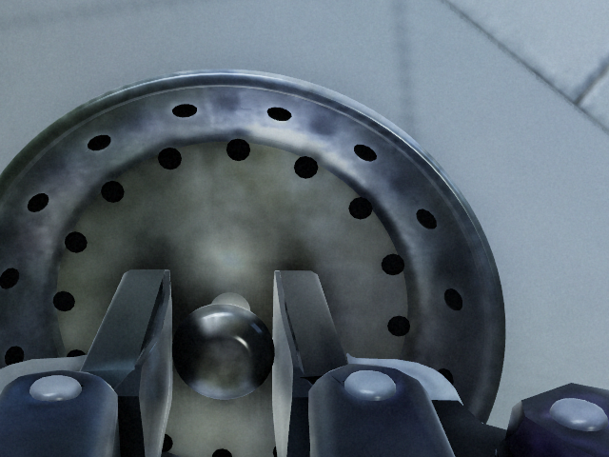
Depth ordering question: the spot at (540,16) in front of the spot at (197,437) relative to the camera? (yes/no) No
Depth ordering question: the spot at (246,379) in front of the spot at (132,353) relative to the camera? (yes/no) No
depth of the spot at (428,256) Depth: 12.1 centimetres.
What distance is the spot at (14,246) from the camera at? That's 11.7 centimetres.
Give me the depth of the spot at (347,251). Close to 12.4 centimetres.
